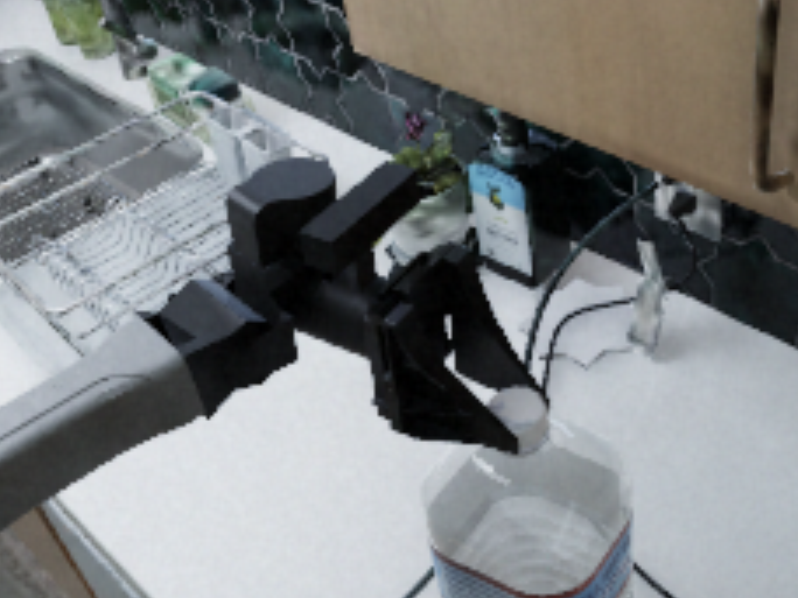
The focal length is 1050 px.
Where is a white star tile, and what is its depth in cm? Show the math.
Pixel: (586, 344)
Opposite edges: (553, 349), (629, 330)
Span in pixels = √((629 - 553)² + (349 - 330)²) = 78 px
Actual span ≈ 8.9 cm
Distance from the camera = focal length × actual span / span in pixels = 1050 × 8.9 / 78 = 119.8 cm
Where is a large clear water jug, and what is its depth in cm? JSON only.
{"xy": [554, 571], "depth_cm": 67.5}
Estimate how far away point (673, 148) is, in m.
0.640
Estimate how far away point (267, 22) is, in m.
1.569
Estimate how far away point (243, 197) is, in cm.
66.9
